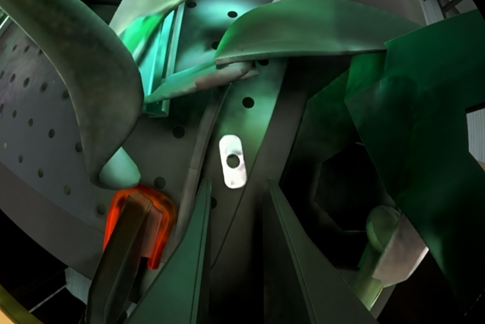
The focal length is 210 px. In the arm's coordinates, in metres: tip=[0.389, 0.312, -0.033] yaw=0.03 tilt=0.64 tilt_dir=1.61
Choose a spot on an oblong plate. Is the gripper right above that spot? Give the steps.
Oblong plate: pixel (234, 182)
Spot straight below the gripper: (235, 187)
Error right in the picture ≈ 0.000 m
Error up in the picture ≈ 0.002 m
Picture right, in the arm's axes = (cos(yaw), sin(yaw)) = (cos(0.03), sin(0.03)) = (1.000, 0.030)
Picture up, in the arm's axes = (-sin(yaw), cos(yaw)) = (-0.030, 1.000)
Move = error right × picture right + error up × picture up = 0.000 × (1.000, 0.030) + 0.002 × (-0.030, 1.000) = (0.000, 0.002) m
Target = tip + move = (0.389, 0.312) + (0.000, 0.002) = (0.389, 0.314) m
Length of the move = √(0.000² + 0.002²) = 0.002 m
Lined up (within 0.02 m)? 0.002 < 0.02, so yes
